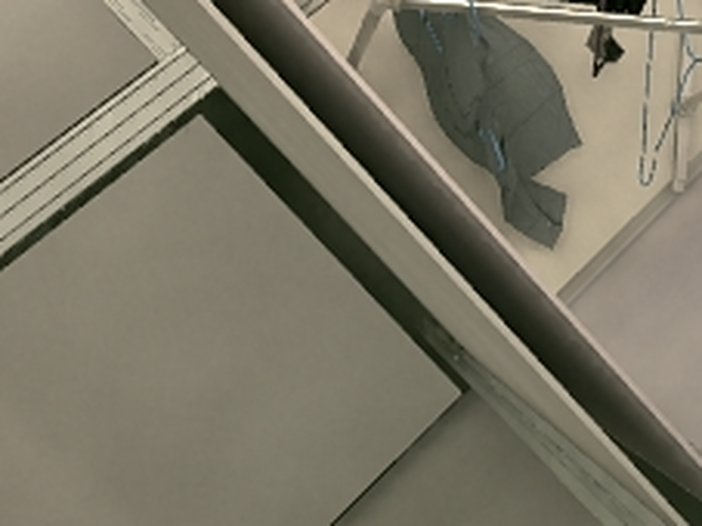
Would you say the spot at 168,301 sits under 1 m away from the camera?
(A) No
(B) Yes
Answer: A
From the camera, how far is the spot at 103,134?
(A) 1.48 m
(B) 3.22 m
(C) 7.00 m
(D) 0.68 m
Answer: A
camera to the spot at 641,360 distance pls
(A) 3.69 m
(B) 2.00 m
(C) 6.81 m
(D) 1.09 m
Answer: D
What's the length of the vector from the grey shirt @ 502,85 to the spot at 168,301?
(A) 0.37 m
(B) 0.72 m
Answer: B
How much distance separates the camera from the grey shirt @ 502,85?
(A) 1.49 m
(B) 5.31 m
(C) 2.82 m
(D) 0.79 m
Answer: A
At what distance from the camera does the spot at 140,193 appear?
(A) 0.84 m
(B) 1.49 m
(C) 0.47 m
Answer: B
